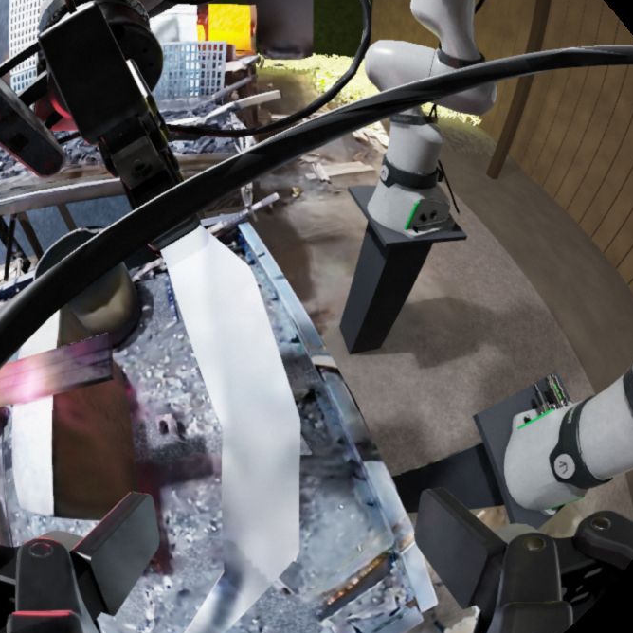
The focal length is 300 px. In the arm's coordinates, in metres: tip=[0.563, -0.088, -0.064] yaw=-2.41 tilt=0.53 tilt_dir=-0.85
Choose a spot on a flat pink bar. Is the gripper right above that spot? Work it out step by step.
Flat pink bar: pixel (9, 390)
Spot straight below the gripper: (286, 507)
Gap right in the picture ≈ -0.356 m
Gap up in the picture ≈ 0.075 m
Picture right, in the arm's axes = (cos(yaw), sin(yaw)) = (cos(-2.41), sin(-2.41)) = (-0.744, -0.668)
Picture up, in the arm's axes = (-sin(yaw), cos(yaw)) = (0.668, -0.744)
Move = gap right × picture right + gap up × picture up = -0.356 × (-0.744, -0.668) + 0.075 × (0.668, -0.744) = (0.315, 0.182) m
Goal = tip + move = (0.563, -0.088) + (0.315, 0.182) = (0.878, 0.094) m
Length of the move = √(0.315² + 0.182²) = 0.364 m
Lined up (within 0.02 m)? 0.364 ≥ 0.02, so no
